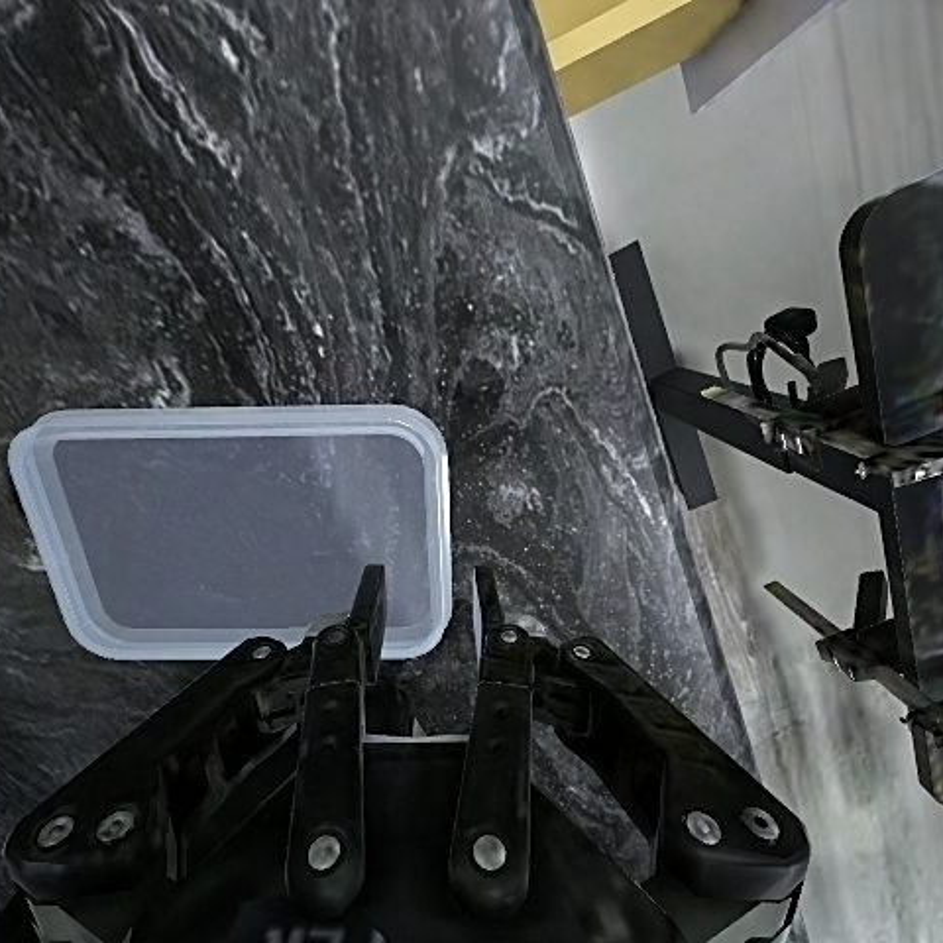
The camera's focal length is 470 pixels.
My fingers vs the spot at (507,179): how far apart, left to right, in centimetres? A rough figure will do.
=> right 3 cm
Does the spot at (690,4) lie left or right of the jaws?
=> right
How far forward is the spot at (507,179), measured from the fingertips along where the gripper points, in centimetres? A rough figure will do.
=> 8 cm
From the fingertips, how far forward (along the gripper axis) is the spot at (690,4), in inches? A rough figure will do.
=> 6 in
